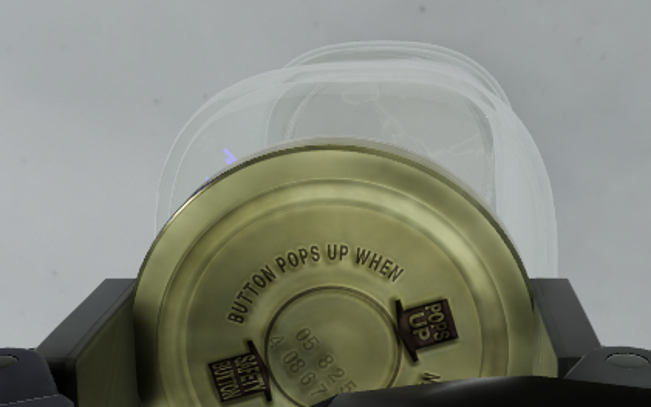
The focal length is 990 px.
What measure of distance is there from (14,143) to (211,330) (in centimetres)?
20.6

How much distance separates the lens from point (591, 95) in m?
0.318

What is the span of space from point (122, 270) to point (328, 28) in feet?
0.358

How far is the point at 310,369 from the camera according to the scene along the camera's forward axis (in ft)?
0.517

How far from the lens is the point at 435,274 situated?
0.153 meters

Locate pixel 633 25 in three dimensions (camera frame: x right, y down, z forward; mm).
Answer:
(100, -58, 312)

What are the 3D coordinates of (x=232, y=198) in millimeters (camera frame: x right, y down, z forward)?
(-14, -1, 152)

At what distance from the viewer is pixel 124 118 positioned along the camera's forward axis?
335mm

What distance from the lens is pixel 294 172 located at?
0.492 ft

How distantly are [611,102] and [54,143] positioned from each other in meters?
0.186

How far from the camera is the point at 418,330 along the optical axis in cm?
15.5

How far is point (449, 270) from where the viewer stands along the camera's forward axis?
0.152 meters

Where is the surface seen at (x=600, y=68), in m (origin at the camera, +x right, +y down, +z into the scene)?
(0.090, -0.044, 0.316)

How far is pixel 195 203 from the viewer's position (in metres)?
0.153

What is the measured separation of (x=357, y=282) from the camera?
15.4cm

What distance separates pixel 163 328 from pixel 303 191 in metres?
0.031
